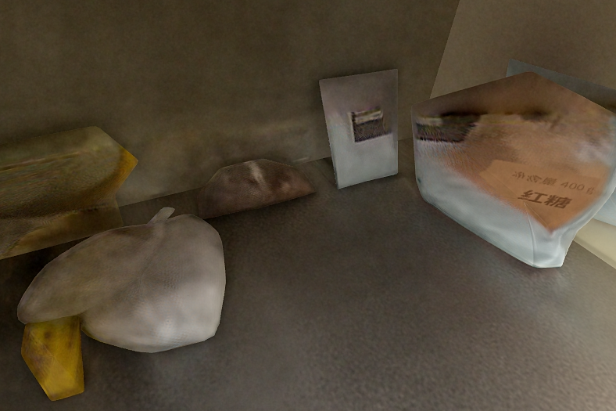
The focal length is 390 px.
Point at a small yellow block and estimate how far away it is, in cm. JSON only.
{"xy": [63, 376], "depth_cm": 29.0}
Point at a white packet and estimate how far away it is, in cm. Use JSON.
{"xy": [368, 127], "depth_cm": 51.5}
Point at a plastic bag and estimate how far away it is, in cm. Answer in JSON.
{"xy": [541, 142], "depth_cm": 38.3}
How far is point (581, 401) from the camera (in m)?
0.31
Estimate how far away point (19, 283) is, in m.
0.37
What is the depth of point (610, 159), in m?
0.36
